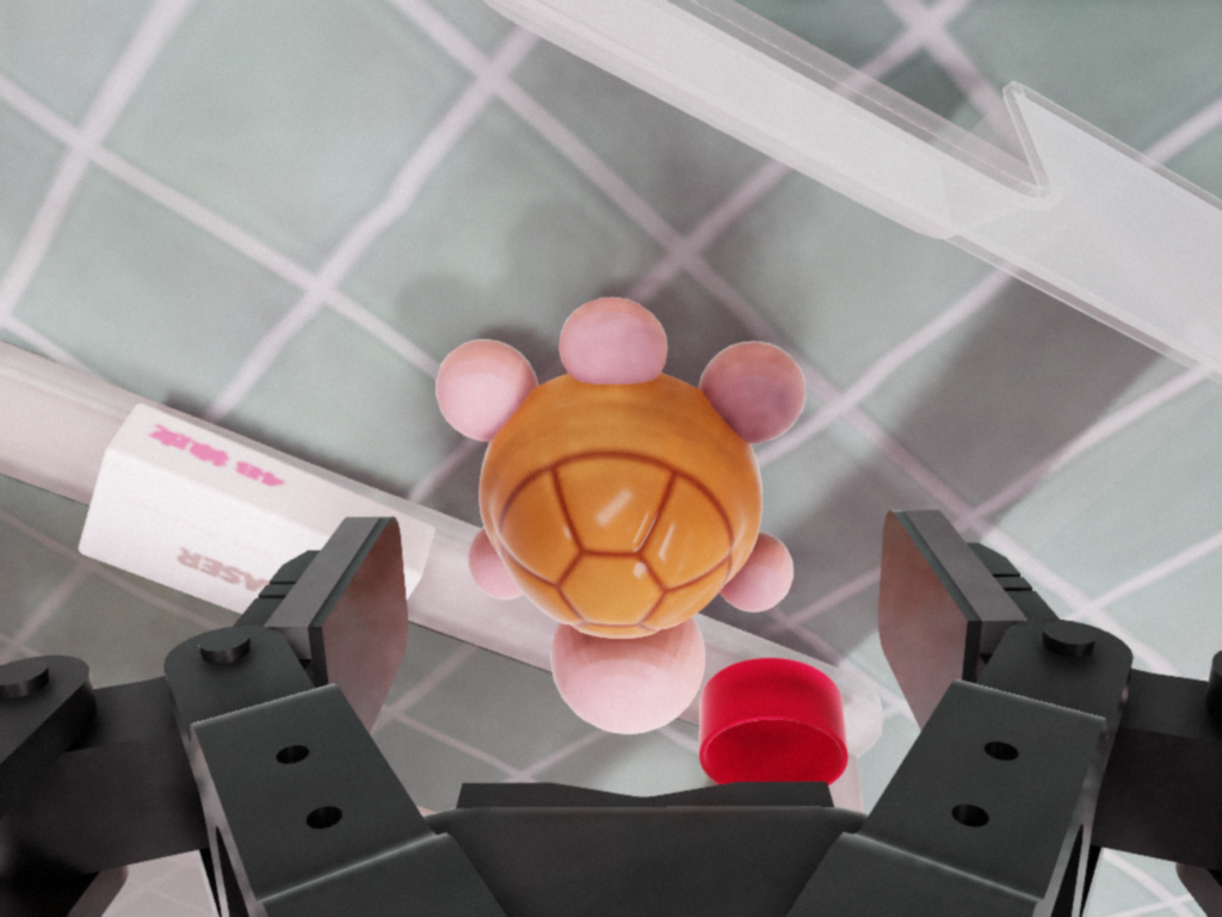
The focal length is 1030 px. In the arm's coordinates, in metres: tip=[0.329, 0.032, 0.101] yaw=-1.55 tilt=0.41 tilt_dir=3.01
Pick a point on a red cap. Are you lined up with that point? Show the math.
Red cap: pixel (802, 701)
Where the gripper would land: (646, 490)
Gap right in the image: about 0.031 m
Gap up in the image: about -0.058 m
Image right, in the arm's axes = (cos(yaw), sin(yaw)) = (cos(-1.55), sin(-1.55)) = (0.021, -1.000)
Image up, in the arm's axes = (-sin(yaw), cos(yaw)) = (1.000, 0.021)
Move = gap right * image right + gap up * image up = 0.031 * (0.021, -1.000) + (-0.058) * (1.000, 0.021) = (-0.057, -0.032) m
Target = tip + move = (0.329, 0.032) + (-0.057, -0.032) = (0.272, 0.000) m
Distance to move = sqrt((-0.057)^2 + (-0.032)^2) = 0.065 m
Lined up (within 0.02 m)? 0.065 >= 0.02, so no
